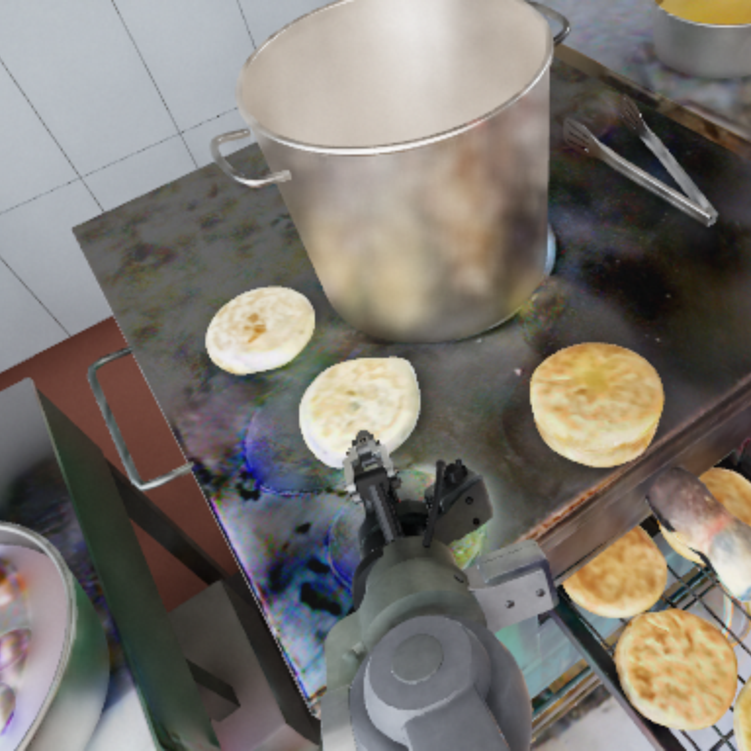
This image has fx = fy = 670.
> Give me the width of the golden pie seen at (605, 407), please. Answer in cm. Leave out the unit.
12
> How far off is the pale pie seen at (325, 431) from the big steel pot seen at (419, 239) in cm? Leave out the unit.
20
